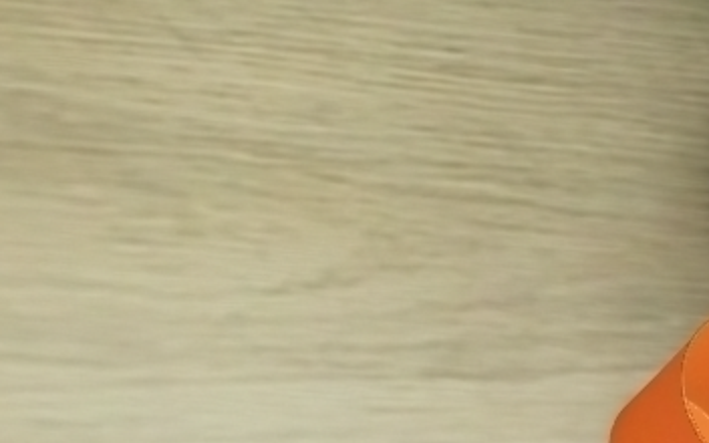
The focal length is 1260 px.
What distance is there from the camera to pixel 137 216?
0.316m

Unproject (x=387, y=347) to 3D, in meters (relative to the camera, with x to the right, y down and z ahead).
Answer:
(0.008, 0.031, 0.315)

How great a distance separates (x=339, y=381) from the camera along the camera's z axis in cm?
30.9

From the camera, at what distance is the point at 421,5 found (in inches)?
14.15

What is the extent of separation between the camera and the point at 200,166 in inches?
12.81

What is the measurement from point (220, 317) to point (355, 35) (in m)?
0.092

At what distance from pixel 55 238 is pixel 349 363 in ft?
0.258

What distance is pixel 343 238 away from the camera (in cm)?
32.5

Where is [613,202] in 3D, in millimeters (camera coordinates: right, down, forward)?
(70, -5, 344)

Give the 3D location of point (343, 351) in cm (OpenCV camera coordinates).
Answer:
(-0.3, 3.2, 31.2)

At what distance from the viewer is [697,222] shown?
13.65 inches

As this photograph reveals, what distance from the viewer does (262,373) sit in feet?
1.004

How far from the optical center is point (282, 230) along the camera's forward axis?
322 millimetres

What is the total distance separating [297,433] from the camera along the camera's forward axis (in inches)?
11.87
